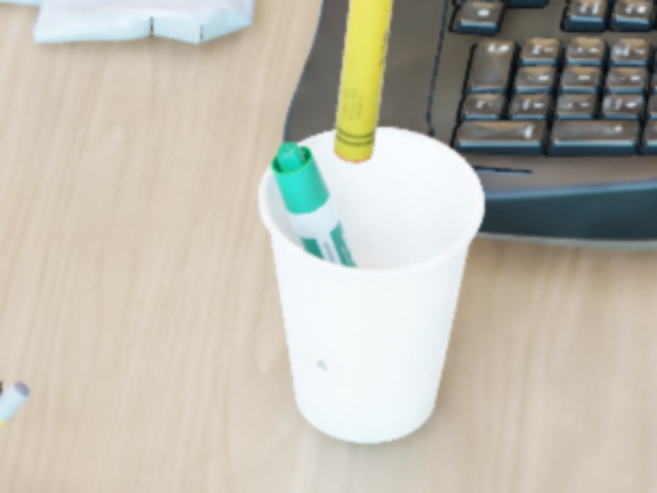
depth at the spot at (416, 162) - 152 centimeters
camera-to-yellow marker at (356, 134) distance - 145 centimeters
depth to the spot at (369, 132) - 145 centimeters
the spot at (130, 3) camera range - 173 centimeters
